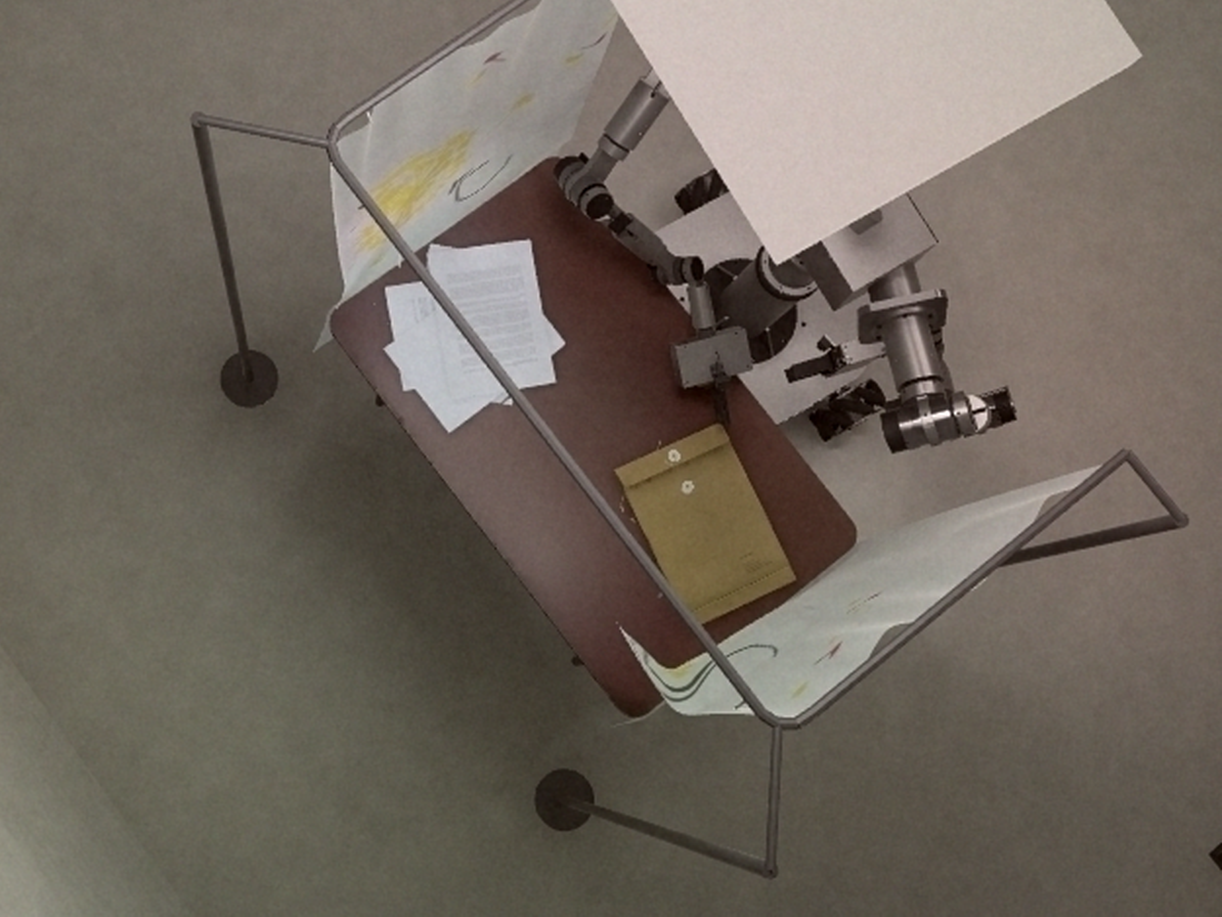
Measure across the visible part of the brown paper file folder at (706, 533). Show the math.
Real size ~ 34.2 cm
Endpoints: (664, 445), (741, 605)
Size in pixels = sqrt((741 - 664)**2 + (605 - 445)**2) = 178 px
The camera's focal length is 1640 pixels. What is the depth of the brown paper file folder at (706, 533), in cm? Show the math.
Depth = focal length * real size / size in pixels = 1640 * 34.2 / 178 = 315.1 cm
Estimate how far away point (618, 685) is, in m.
3.126
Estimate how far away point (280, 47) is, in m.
4.124
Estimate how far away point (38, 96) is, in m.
4.038
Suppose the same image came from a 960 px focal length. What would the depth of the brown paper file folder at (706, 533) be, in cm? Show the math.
Depth = focal length * real size / size in pixels = 960 * 34.2 / 178 = 184.4 cm
